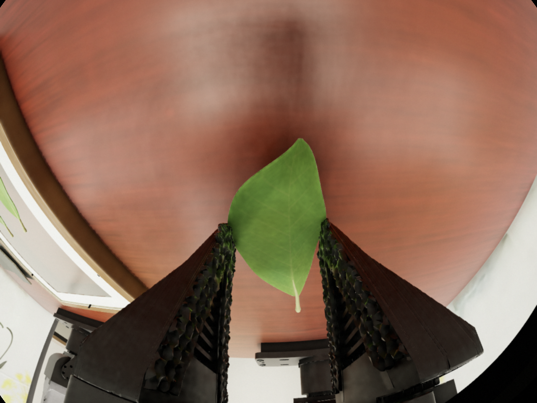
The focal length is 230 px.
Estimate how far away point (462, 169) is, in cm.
12.2
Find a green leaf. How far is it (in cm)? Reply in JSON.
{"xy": [280, 219], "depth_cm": 9.6}
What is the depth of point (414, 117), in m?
0.10
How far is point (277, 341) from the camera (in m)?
0.30
